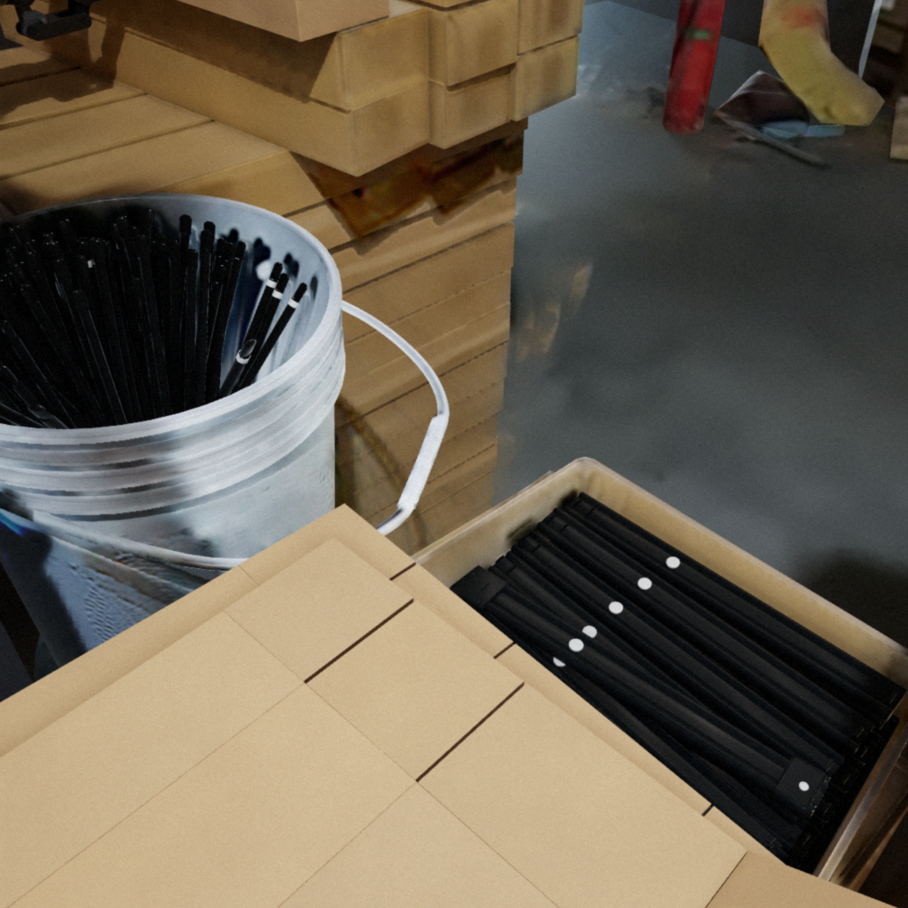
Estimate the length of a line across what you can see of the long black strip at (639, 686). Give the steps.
Real span ≈ 28.4 cm
Opposite edges: (465, 575), (820, 801)
Span in pixels = sqrt((820 - 465)^2 + (801 - 575)^2) = 421 px
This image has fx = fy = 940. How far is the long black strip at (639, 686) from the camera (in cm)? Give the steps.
Depth = focal length * real span / span in pixels = 940 * 28.4 / 421 = 63.4 cm
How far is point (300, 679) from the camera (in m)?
0.350
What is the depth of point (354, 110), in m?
0.794
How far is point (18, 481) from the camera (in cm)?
56.8
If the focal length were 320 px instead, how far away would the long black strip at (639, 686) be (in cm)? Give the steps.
Depth = focal length * real span / span in pixels = 320 * 28.4 / 421 = 21.6 cm
